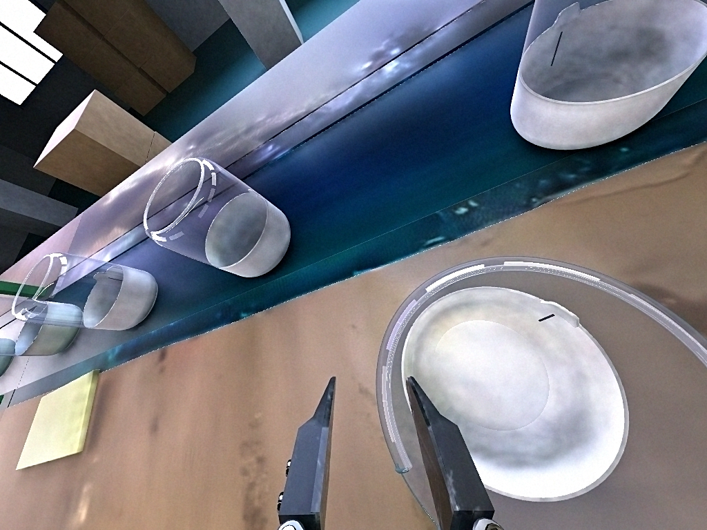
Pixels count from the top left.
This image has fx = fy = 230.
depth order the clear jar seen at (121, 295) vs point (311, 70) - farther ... point (311, 70)
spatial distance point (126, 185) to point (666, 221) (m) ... 1.594
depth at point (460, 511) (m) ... 0.068
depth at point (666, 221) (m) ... 0.250
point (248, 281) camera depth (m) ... 0.500
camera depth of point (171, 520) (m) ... 0.376
